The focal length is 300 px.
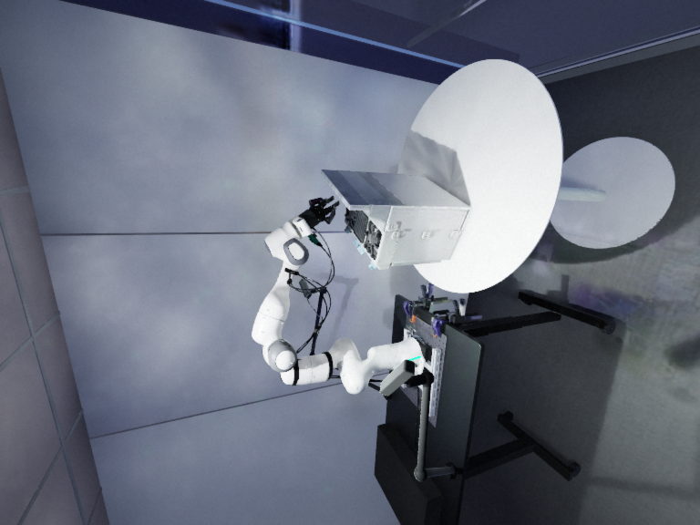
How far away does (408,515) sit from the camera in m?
1.47

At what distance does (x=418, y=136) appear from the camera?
4.768ft

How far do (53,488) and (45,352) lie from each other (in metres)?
0.63

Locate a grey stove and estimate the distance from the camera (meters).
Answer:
(417, 215), 1.087 meters

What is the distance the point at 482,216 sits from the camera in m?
1.12

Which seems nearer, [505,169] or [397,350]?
[505,169]

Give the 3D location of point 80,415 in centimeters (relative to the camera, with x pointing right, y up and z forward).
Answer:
(-149.5, -84.7, 164.5)

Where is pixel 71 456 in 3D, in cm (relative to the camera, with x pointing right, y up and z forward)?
(-144.7, -100.6, 154.0)

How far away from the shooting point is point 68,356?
1.56 meters

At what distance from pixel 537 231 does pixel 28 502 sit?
219.5cm

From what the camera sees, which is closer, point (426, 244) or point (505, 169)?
point (505, 169)

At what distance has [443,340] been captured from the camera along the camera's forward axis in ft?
4.24

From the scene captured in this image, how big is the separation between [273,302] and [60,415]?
133.3 centimetres

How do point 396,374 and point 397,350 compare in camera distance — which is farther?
point 397,350

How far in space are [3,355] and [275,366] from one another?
1037 millimetres

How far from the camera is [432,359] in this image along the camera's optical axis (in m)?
1.31

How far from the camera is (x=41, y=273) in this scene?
4.492ft

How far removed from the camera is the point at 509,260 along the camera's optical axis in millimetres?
1023
